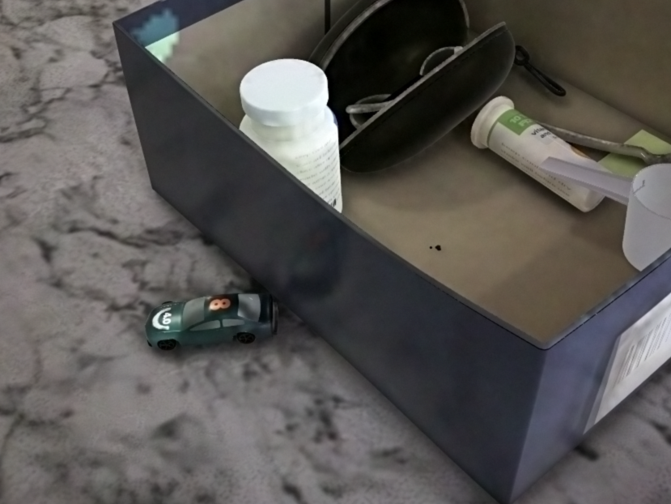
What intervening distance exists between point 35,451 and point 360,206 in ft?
0.752

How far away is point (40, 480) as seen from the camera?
1.459ft

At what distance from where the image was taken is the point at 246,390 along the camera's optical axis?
1.552 ft

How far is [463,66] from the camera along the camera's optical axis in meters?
0.553

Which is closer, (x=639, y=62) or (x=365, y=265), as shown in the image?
(x=365, y=265)

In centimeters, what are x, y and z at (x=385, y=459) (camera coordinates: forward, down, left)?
(44.0, 9.9, -2.4)

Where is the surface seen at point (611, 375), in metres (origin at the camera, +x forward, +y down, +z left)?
(0.402, 0.055, -0.122)

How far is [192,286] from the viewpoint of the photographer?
0.525 m

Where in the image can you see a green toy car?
(261, 320)

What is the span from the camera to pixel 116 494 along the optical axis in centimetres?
43.7

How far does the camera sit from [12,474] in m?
0.448

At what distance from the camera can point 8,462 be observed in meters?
0.453

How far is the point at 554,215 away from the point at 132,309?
251mm

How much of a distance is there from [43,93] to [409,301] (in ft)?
1.299

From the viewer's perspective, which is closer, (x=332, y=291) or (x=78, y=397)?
(x=332, y=291)

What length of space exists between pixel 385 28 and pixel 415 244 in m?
0.187

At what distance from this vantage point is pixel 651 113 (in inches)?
23.13

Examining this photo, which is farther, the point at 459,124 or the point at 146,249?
the point at 459,124
